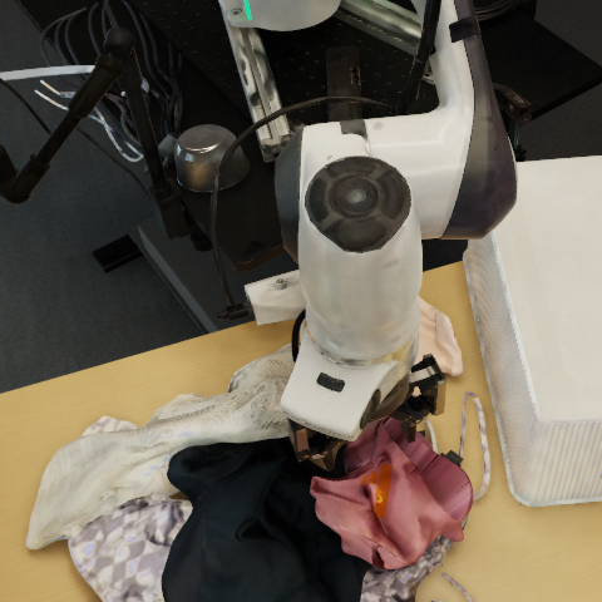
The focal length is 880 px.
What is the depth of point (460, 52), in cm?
64.5
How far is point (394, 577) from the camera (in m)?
0.891
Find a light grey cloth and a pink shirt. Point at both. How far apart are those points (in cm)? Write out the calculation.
Light grey cloth: at (99, 480), depth ≈ 92.3 cm
Pink shirt: at (389, 513), depth ≈ 84.5 cm
Difference in the image plane ≈ 30.4 cm
Depth difference = 92.3 - 84.5 = 7.8 cm
Total distance = √(difference in the image plane² + depth difference²) = √(30.4² + 7.8²) = 31.4 cm
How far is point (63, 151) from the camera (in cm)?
242.9
